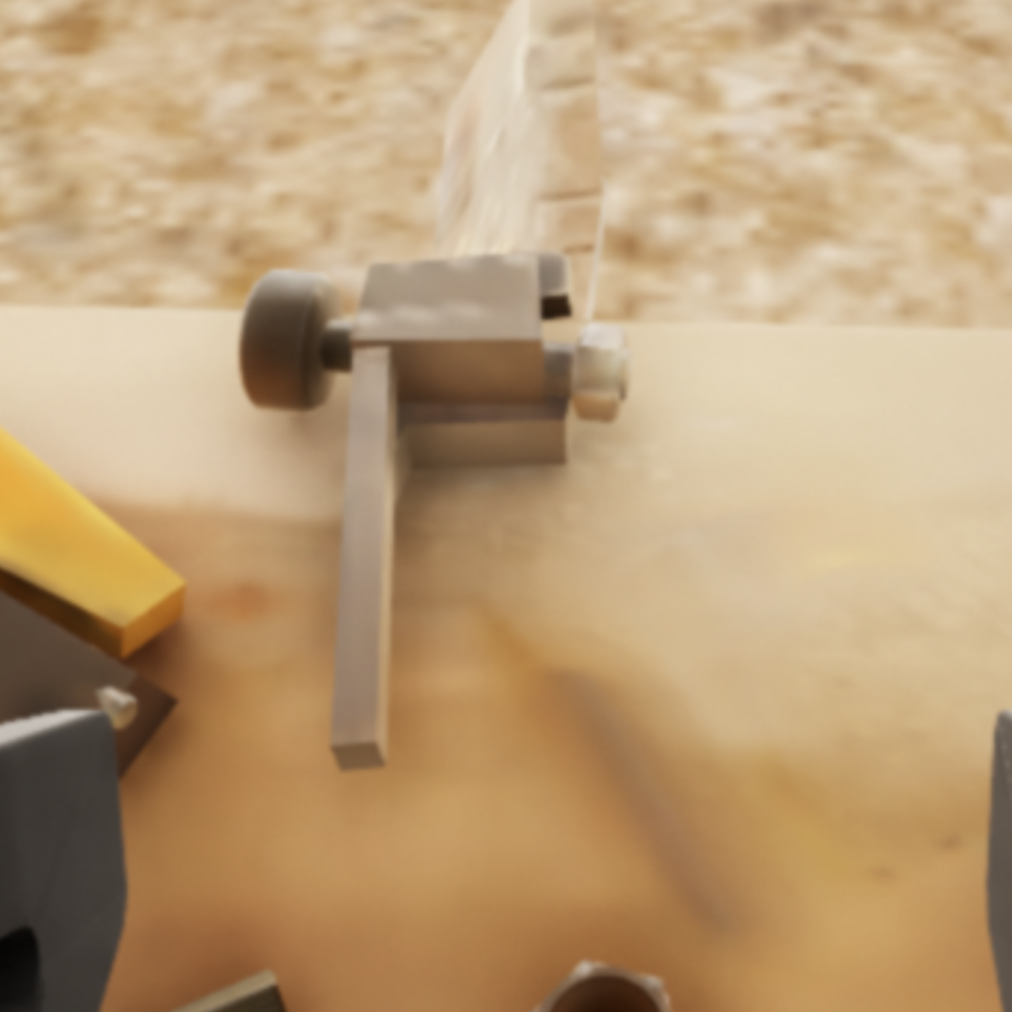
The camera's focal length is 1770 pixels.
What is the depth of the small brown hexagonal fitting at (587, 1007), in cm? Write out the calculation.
Actual span ≈ 1.6 cm
Endpoints: (535, 1007), (670, 1007)
Span in pixels = 670 − 535 = 135 px
Depth = focal length × actual span ÷ span in pixels = 1770 × 1.6 ÷ 135 = 21.0 cm
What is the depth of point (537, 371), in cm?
26.1
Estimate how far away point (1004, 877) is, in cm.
10.4
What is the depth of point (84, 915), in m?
0.10
